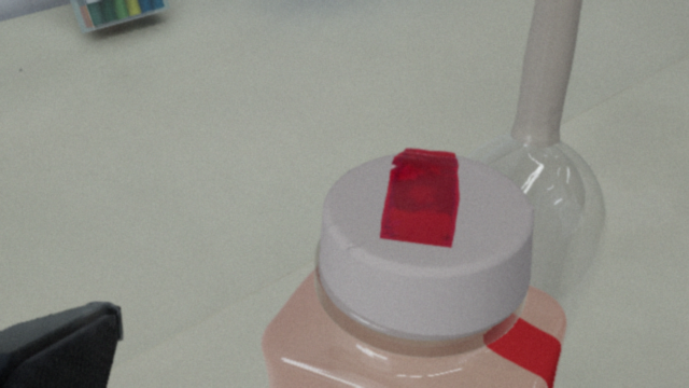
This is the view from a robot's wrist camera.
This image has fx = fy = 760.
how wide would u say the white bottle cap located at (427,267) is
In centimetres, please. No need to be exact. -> 4 cm
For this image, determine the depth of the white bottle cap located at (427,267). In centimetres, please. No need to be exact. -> 12 cm
